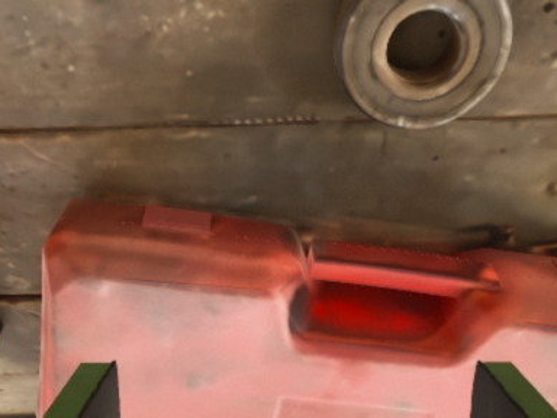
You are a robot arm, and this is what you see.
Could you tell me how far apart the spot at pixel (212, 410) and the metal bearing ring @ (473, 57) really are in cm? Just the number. 31.9
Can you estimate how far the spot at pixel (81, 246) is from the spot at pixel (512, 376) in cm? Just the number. 32.6
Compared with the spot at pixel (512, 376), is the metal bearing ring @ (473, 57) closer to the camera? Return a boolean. false
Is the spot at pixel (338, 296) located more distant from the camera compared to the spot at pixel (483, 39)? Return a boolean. true
